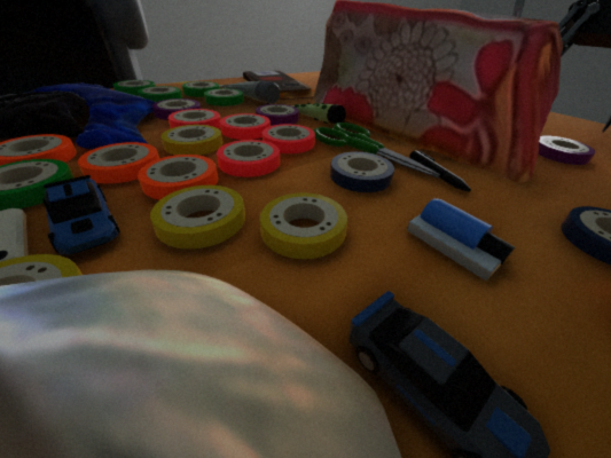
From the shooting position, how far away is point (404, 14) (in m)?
0.278

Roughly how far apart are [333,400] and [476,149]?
25.9 centimetres

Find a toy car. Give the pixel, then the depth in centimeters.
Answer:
[378,332], 10.7 centimeters

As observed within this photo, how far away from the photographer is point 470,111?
0.240 m

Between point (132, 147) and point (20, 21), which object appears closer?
point (132, 147)

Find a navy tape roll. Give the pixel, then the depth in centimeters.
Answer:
(370,178), 20.9 centimeters

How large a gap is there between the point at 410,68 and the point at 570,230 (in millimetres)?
208

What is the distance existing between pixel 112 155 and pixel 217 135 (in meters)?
0.084

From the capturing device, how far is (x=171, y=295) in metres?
0.077

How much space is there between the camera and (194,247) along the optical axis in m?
0.162

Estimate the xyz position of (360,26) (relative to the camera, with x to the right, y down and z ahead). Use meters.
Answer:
(0.064, -0.234, 0.308)

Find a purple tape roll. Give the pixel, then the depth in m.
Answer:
(549, 147), 0.269 m

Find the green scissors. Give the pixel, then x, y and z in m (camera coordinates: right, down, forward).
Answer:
(365, 143), at (0.060, -0.085, 0.269)

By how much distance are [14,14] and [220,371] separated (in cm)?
56.4

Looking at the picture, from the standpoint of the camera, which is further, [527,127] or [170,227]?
[527,127]

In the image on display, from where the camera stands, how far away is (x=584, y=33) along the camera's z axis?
0.867 feet

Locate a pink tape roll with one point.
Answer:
(243, 162)

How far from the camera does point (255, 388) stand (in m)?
0.071

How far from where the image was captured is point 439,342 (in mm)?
97

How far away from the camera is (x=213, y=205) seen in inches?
7.47

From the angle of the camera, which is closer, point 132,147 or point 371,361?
point 371,361

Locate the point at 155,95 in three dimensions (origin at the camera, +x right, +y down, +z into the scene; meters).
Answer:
(-0.194, -0.176, 0.375)

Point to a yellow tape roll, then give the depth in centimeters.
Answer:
(327, 238), 15.4 centimeters
